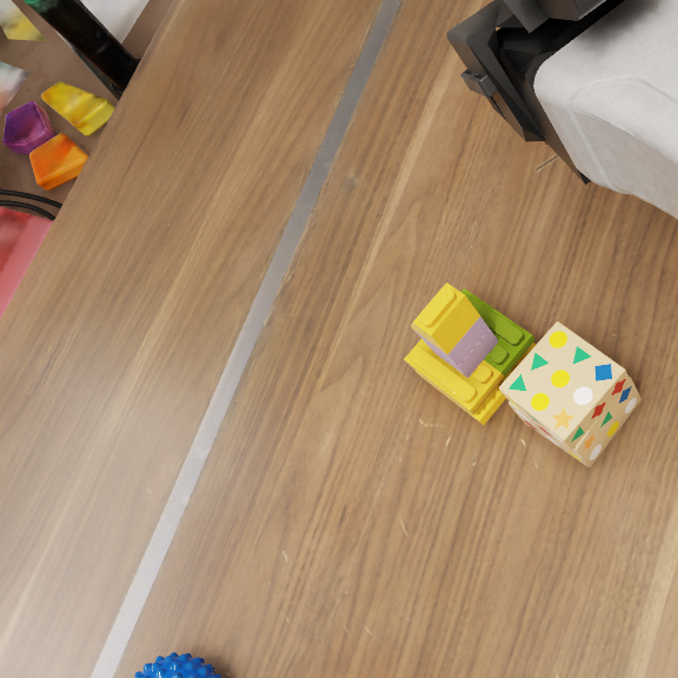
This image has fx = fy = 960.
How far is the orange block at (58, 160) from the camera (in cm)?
112.6
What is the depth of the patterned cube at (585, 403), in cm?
62.1
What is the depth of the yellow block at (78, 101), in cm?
109.7
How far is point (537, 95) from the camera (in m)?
0.358
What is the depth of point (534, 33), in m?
0.374
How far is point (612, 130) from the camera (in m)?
0.327
